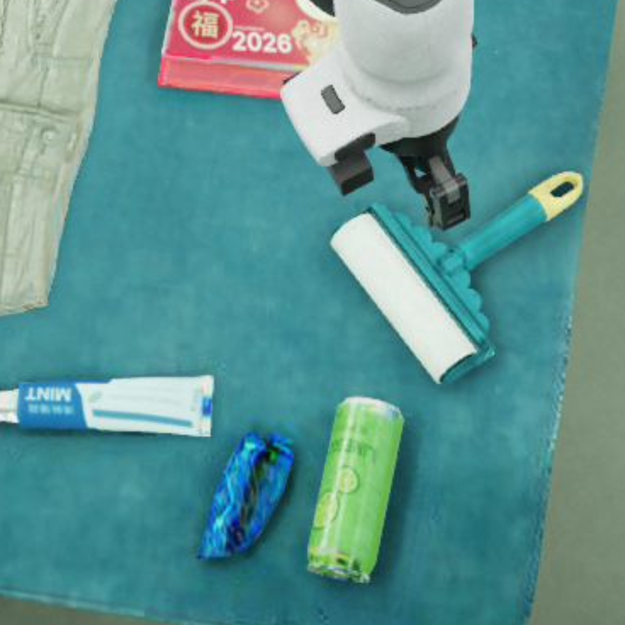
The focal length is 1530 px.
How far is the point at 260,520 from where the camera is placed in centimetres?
129.2

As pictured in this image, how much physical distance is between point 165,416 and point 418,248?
267mm

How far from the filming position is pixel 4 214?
1.412m

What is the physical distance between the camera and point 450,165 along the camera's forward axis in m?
1.166

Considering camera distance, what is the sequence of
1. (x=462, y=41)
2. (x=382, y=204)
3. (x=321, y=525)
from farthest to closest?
(x=382, y=204) → (x=321, y=525) → (x=462, y=41)

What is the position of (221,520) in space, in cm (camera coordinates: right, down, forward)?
(-7.7, 17.6, 129.1)

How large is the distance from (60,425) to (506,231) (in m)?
0.426

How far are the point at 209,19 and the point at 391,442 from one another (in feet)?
1.490

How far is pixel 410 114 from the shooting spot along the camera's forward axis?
3.409 ft

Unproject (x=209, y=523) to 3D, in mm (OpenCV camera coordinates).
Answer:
(-87, 180, 1295)

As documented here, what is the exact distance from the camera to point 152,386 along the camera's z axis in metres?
1.341

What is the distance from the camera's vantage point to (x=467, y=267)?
134.0 cm

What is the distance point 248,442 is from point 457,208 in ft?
0.981

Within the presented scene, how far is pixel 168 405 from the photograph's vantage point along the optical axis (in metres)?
1.338

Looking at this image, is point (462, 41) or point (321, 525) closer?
point (462, 41)

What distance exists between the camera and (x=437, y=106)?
1038mm
